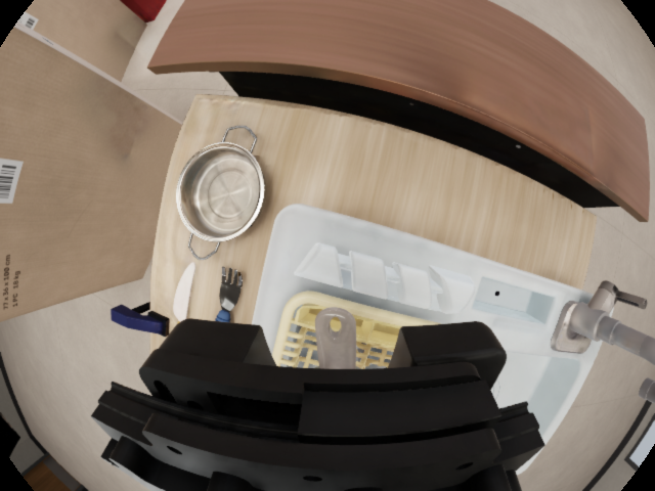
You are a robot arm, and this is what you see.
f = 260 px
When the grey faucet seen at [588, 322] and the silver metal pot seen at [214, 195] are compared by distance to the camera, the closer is the grey faucet.
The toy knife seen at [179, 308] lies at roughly 28.1 centimetres from the camera.
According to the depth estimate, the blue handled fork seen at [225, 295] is 27.7 centimetres from the camera.
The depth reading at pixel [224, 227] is 27.4 centimetres.
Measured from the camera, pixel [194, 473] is 2.9 centimetres away.
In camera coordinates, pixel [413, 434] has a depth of 2.7 centimetres.
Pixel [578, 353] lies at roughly 17.2 centimetres from the camera.
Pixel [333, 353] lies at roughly 13.1 centimetres from the camera.
